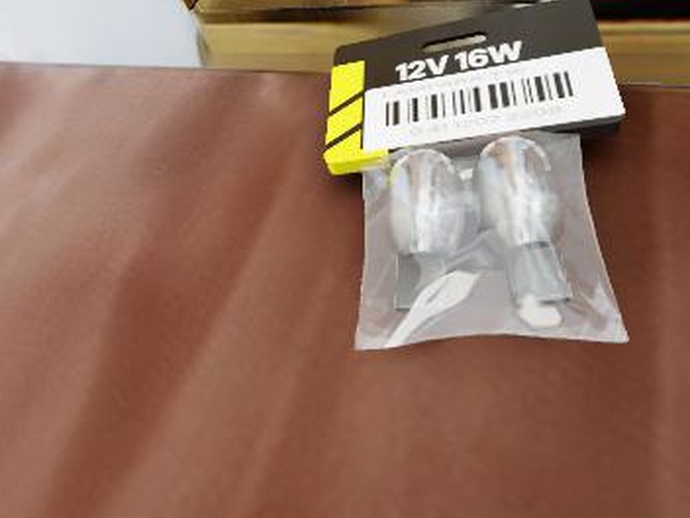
Pixel (238, 460) lies at a distance from the packet at (434, 157) of about 6.7 centimetres.
The packet at (434, 157) appears at a camera distance of 9.5 centimetres.
Looking through the camera, pixel (308, 332) is about 10.4 centimetres away.
